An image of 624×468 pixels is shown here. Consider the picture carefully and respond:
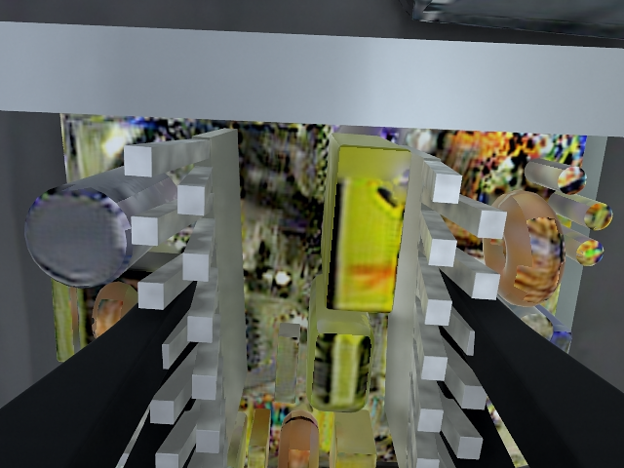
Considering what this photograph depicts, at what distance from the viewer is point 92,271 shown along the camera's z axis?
3.76 inches

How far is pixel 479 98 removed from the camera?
0.158ft

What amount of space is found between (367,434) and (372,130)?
0.084 m

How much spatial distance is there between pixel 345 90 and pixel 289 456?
4.26 inches

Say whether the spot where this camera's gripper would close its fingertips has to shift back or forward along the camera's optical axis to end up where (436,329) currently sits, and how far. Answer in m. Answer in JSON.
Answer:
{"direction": "back", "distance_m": 0.021}

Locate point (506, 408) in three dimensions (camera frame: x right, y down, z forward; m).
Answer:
(0.027, 0.024, 0.066)

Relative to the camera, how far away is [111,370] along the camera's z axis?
0.063 m

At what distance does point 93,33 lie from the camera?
4.7 cm

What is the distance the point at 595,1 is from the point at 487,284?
0.071 m

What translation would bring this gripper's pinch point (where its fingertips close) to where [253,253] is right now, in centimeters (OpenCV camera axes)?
(-1.8, -0.2, 2.4)

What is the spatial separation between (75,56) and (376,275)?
0.062 meters

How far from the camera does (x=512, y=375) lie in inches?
2.52

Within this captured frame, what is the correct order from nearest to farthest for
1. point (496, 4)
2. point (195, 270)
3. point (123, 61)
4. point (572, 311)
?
point (123, 61) < point (195, 270) < point (496, 4) < point (572, 311)

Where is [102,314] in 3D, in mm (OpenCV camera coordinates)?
(-50, 19, 113)

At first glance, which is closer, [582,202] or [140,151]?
[140,151]

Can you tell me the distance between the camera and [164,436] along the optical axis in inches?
3.55

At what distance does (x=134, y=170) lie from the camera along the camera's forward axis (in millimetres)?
68

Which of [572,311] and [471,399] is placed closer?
[471,399]

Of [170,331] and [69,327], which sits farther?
[69,327]

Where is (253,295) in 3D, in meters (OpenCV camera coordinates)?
(-0.017, 0.018, 0.137)

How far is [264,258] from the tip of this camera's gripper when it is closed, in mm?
29

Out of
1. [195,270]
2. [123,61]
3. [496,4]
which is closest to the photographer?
[123,61]

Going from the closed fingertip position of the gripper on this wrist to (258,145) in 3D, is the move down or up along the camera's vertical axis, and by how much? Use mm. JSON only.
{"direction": "up", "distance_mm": 31}

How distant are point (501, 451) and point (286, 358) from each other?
0.061 meters

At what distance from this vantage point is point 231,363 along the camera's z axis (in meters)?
0.115

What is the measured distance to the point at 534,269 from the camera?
3.99 inches

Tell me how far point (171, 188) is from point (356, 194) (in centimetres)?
5.8
